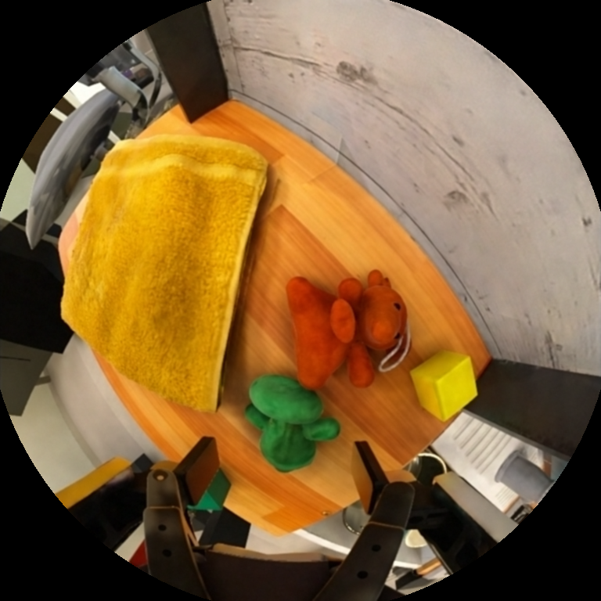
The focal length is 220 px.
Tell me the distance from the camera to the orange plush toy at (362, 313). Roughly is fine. Roughly 4 in.
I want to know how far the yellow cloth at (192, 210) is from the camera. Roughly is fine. Roughly 4 in.
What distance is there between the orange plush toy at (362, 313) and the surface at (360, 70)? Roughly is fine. Roughly 5 in.
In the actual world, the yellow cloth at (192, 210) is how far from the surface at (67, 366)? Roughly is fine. Roughly 59 in.
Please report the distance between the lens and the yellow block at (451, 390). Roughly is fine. Roughly 4 in.
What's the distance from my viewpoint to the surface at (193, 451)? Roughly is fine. Roughly 3 in.
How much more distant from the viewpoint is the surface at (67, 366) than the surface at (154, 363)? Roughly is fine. Roughly 23 in.
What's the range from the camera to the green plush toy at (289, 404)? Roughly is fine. Roughly 4 in.
